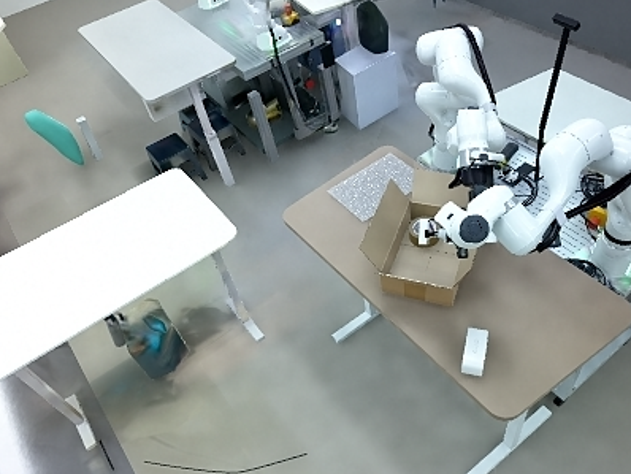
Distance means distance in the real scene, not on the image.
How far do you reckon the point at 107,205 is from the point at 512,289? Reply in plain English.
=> The actual distance between the point at 107,205 and the point at 512,289 is close to 1.73 metres.
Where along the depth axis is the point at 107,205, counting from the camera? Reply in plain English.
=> The z-distance from the camera to the point at 107,205 is 2.45 metres.
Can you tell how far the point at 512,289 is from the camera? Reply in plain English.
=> From where the picture was taken, the point at 512,289 is about 1.78 metres away.
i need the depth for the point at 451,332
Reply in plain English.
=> From the viewpoint of this photo, the point at 451,332 is 1.70 metres away.
